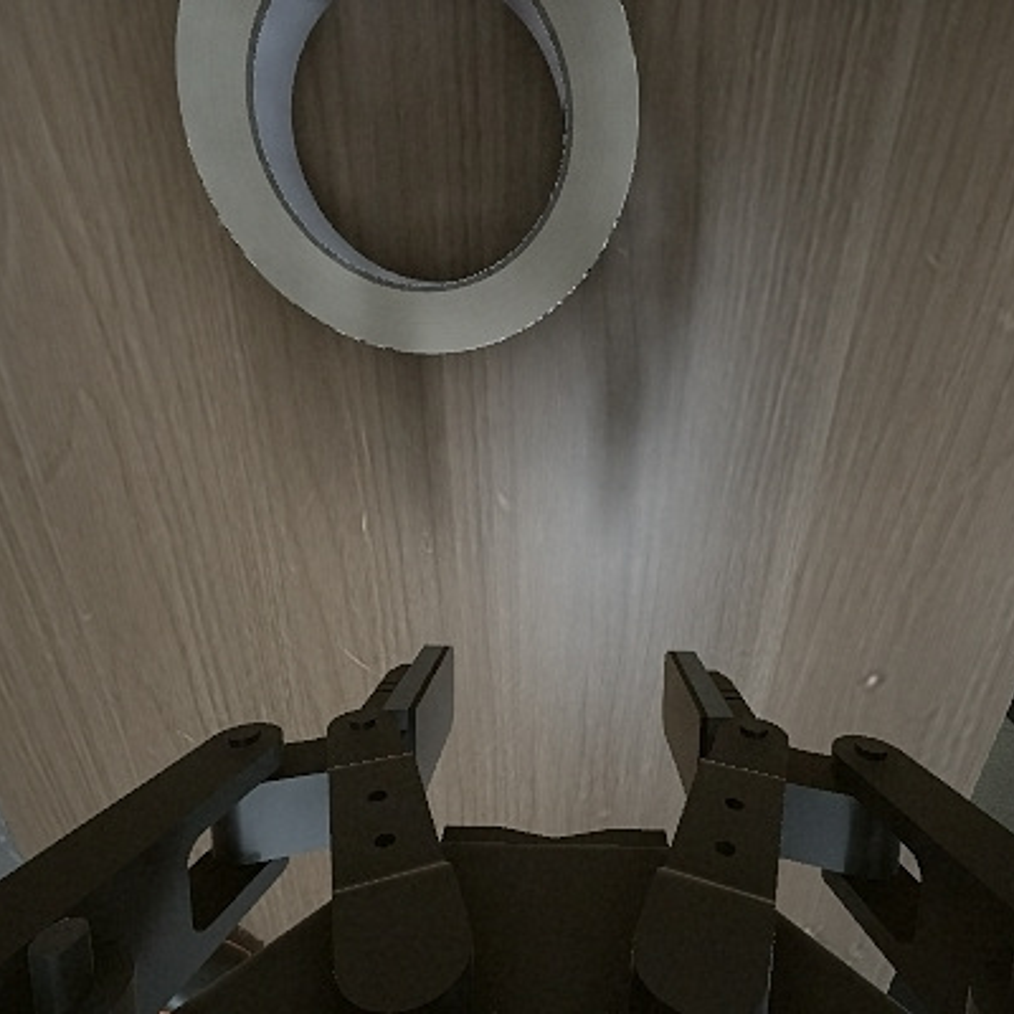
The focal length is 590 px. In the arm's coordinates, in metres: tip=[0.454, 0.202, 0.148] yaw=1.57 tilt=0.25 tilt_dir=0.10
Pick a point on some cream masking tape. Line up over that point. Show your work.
Cream masking tape: at (254, 79)
Where the gripper would land: (556, 543)
Gap right in the picture ≈ -0.078 m
Gap up in the picture ≈ 0.140 m
Picture right, in the arm's axes = (cos(yaw), sin(yaw)) = (cos(1.57), sin(1.57)) = (0.001, 1.000)
Picture up, in the arm's axes = (-sin(yaw), cos(yaw)) = (-1.000, 0.001)
Move = gap right · picture right + gap up · picture up = -0.078 · (0.001, 1.000) + 0.140 · (-1.000, 0.001) = (-0.140, -0.078) m
Target = tip + move = (0.454, 0.202) + (-0.140, -0.078) = (0.314, 0.124) m
Length of the move = √((-0.140)² + (-0.078)²) = 0.160 m
Lined up before moving (within 0.02 m)? 0.160 ≥ 0.02, so no
